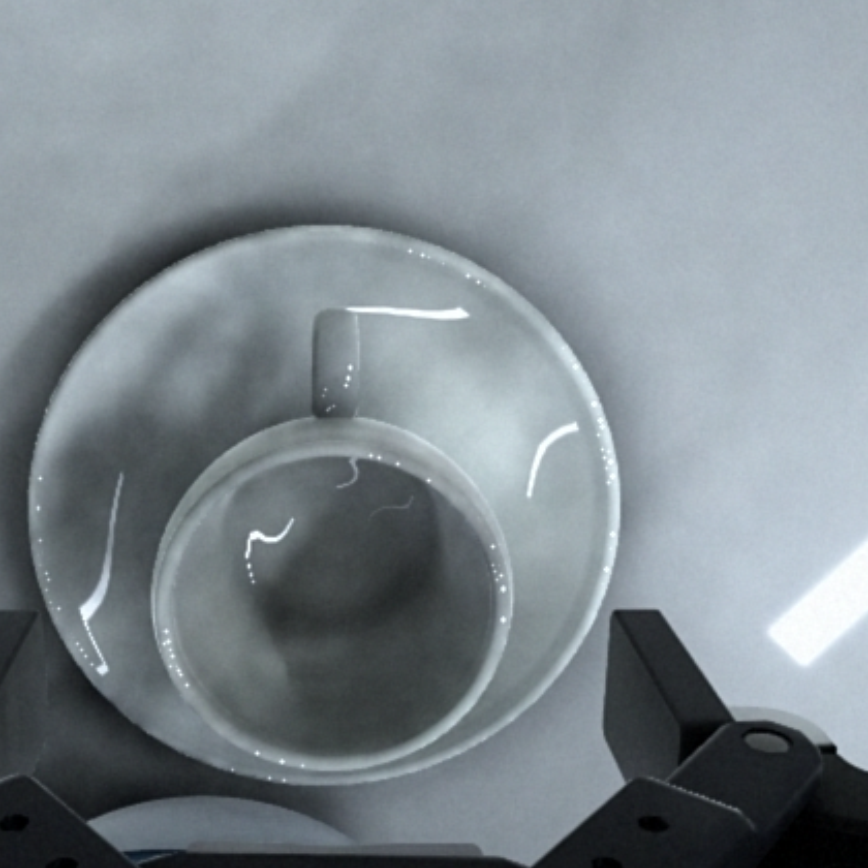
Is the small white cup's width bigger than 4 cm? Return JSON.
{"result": true}

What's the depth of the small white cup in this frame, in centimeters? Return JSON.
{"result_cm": 26}

